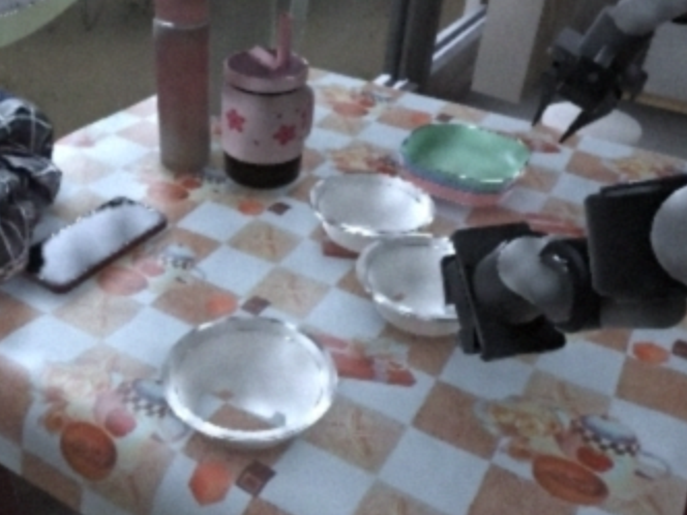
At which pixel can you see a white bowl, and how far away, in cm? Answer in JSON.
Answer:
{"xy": [290, 362], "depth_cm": 61.5}

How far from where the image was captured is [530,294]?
460 mm

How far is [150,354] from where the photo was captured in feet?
2.076

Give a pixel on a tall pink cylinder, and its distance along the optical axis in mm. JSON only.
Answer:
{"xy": [193, 89], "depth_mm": 844}

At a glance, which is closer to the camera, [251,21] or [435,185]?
[435,185]

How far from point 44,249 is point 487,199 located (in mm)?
500

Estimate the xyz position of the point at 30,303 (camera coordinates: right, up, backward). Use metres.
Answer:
(-0.297, -0.043, -0.668)

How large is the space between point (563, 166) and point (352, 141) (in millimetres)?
279

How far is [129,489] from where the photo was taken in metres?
0.542

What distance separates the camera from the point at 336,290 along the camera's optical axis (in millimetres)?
736

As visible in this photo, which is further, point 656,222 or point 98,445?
point 98,445

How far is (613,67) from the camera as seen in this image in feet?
2.581

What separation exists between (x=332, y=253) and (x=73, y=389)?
1.041 ft

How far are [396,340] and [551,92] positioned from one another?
33.8 centimetres

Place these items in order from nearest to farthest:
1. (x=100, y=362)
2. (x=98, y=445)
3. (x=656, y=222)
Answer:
(x=656, y=222), (x=98, y=445), (x=100, y=362)

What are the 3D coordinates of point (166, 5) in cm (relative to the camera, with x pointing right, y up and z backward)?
(-19.5, 27.7, -78.7)

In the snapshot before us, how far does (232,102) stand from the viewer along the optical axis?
0.823m

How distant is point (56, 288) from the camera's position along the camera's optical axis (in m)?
0.680

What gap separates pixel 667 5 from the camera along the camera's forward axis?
0.725 meters
